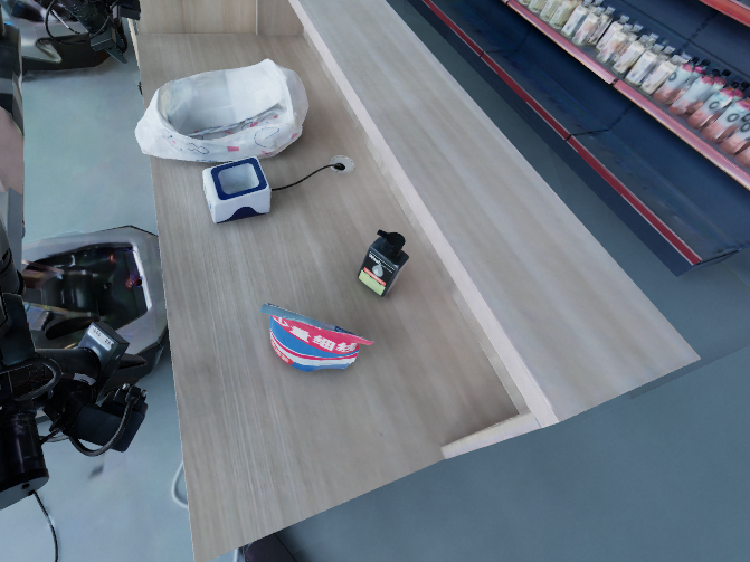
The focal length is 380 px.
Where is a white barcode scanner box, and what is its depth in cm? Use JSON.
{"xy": [237, 186], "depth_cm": 70.1}
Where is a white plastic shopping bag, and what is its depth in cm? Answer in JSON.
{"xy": [225, 133], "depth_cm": 87.4}
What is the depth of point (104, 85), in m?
2.058
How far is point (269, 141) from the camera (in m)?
0.789
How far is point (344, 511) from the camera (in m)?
1.093
